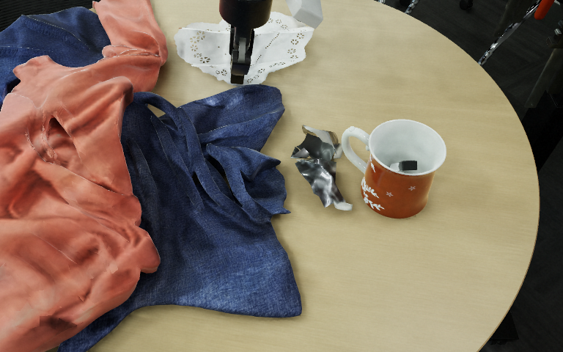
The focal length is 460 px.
Is the grey crumpled wrapper at [315, 171] in excess of 12 inches from the lens?
[A] Yes
[B] No
[A]
Please report the distance between the lens and the red mug at [380, 181].
[A] 34.9 inches
[B] 55.9 inches
[C] 21.8 inches
[D] 89.4 inches
[C]
Determine whether point [538, 163] is positioned farther from the camera than the blue cloth at [212, 270].
[A] No
[B] Yes
[B]
